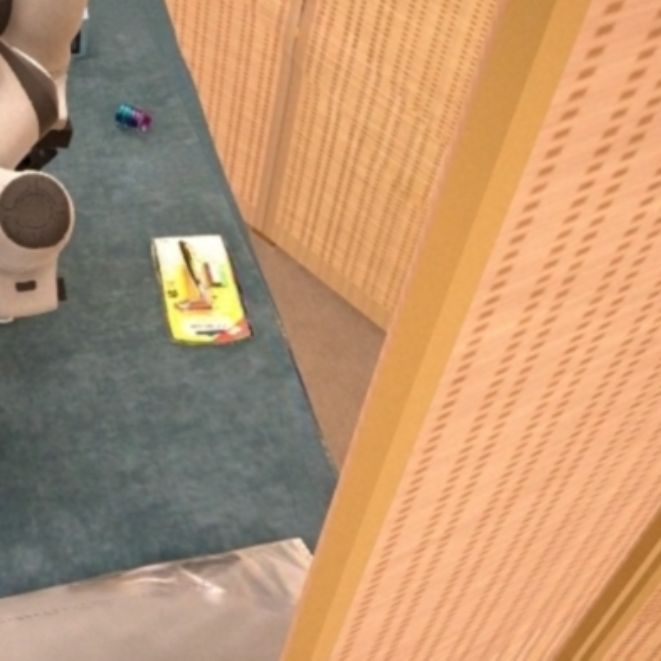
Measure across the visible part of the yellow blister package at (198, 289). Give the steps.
Real size ≈ 11.1 cm
Edge pixels: (161, 297), (240, 281)
Apparent size = √((240 - 161)² + (297 - 281)²) = 81 px
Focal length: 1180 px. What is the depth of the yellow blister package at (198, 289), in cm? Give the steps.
Depth = focal length · real size / apparent size = 1180 · 11.1 / 81 = 161.7 cm
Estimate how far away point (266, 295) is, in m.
1.55
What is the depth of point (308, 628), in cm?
83.0
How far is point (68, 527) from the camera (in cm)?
128.5
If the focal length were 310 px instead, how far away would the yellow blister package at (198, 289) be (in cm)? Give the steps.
Depth = focal length · real size / apparent size = 310 · 11.1 / 81 = 42.5 cm
